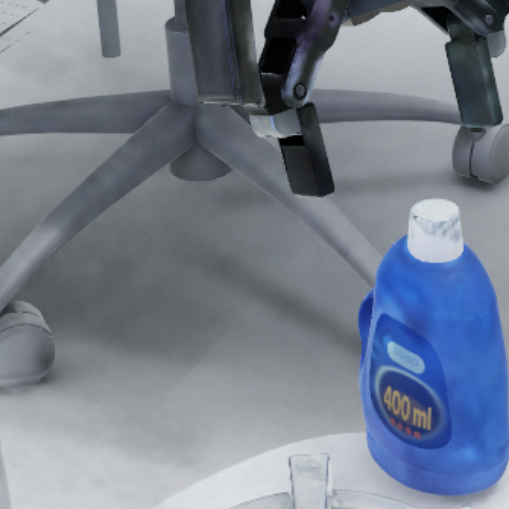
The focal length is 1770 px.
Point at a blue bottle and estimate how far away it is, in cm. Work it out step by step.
Position in the image: (421, 397)
Endpoints: (360, 367), (507, 362)
Size in the image = √((507 - 360)² + (367 - 362)²) = 147 px
True size ≈ 6.5 cm
Depth = focal length · true size / size in the image = 1770 · 6.5 / 147 = 78.3 cm
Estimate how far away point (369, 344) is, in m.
0.748
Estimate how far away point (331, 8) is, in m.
0.679
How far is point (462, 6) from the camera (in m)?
0.724
